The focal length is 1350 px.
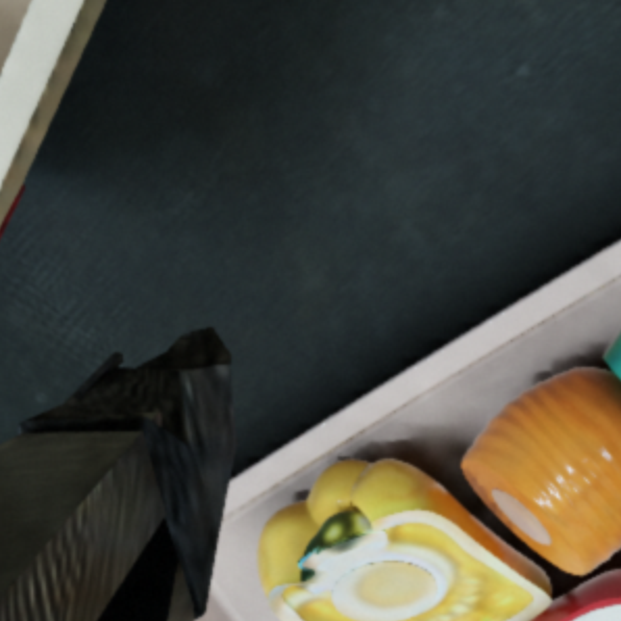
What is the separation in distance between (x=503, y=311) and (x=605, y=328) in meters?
0.03

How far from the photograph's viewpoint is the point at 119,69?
0.26 metres

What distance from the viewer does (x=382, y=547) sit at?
28.2 centimetres

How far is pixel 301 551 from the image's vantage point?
0.957 feet

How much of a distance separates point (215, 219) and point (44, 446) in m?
0.16

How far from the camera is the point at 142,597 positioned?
12.5cm

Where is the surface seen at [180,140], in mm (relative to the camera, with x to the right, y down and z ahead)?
(-25, -33, 265)

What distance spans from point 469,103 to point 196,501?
0.480ft

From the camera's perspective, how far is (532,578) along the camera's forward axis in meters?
0.29

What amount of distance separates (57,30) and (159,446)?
5.4 cm

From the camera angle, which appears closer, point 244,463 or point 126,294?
point 126,294

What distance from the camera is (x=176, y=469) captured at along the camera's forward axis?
0.12 metres

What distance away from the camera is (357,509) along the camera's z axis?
0.945ft

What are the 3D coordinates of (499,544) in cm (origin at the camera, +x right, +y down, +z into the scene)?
(4.1, 5.1, 29.1)

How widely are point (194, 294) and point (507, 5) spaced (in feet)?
0.29

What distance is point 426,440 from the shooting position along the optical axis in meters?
0.30

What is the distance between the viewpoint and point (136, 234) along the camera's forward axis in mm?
277

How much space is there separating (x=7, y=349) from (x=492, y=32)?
123 mm

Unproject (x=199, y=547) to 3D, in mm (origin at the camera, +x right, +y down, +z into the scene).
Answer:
(-11, 23, 131)
